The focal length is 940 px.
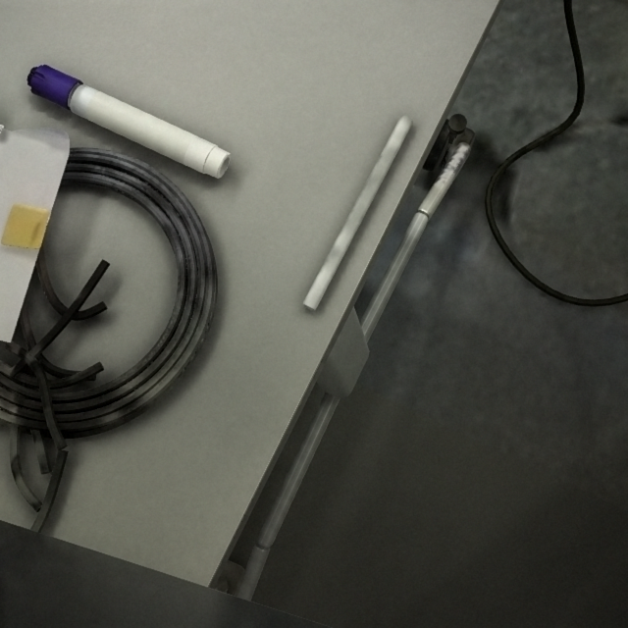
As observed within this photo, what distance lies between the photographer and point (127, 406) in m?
0.502

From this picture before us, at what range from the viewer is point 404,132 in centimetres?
53.6

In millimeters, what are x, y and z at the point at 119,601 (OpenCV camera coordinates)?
(-32, 47, 152)

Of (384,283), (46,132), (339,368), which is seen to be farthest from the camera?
(384,283)

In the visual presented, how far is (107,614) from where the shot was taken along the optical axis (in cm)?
12.7

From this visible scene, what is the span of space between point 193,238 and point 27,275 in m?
0.091

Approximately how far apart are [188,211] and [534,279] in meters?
0.824

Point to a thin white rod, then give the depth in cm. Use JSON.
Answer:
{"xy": [363, 198], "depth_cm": 52.7}

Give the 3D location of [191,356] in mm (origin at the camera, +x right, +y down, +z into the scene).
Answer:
(-66, 23, 508)

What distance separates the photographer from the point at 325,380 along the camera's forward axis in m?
0.990

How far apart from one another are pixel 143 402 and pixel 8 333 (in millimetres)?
80

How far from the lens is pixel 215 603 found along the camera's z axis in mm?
233

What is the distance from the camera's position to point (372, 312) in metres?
1.104

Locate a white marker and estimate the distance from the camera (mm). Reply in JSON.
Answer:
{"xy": [84, 106], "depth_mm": 535}

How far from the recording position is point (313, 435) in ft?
3.530

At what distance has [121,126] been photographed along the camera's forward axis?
53.3 centimetres

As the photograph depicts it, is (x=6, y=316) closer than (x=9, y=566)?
No

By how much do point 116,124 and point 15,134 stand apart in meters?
0.055

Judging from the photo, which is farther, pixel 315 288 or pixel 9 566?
pixel 315 288
